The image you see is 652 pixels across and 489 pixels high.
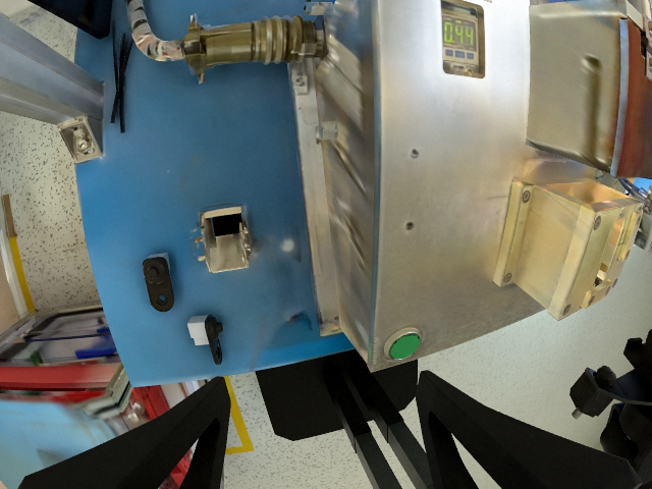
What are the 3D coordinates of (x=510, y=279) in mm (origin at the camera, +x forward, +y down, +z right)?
(213, 27, 142)

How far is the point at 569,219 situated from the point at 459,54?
120 mm

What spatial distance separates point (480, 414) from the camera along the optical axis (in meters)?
0.06

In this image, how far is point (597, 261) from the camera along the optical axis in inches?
6.20

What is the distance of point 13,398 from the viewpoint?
0.41m

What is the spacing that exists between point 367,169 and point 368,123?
0.03m

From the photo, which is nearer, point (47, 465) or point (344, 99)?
point (344, 99)

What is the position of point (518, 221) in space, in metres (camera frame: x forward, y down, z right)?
(0.189, -0.016, 0.132)

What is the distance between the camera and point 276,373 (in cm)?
100.8

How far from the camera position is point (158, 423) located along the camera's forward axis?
0.199ft

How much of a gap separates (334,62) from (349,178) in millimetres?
86

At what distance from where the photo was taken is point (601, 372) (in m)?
0.14

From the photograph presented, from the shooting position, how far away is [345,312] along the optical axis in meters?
0.28

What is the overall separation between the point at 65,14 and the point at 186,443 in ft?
1.02

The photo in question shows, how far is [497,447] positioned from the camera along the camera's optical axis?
0.05 m

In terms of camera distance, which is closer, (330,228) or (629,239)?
(629,239)

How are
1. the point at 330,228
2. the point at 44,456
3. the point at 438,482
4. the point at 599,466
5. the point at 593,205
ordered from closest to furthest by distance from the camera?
the point at 599,466 < the point at 438,482 < the point at 593,205 < the point at 330,228 < the point at 44,456
